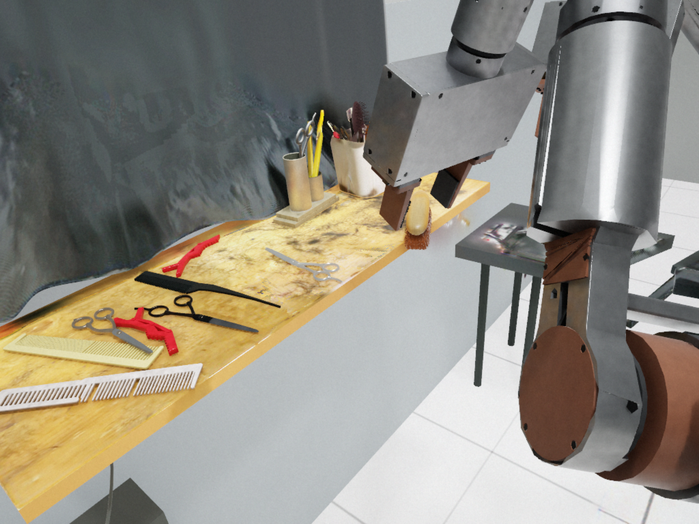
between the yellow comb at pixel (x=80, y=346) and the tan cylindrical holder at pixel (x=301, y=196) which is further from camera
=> the tan cylindrical holder
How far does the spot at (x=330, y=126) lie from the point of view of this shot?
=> 91.4 cm
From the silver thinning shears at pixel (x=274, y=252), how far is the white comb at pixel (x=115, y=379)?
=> 29.5 cm
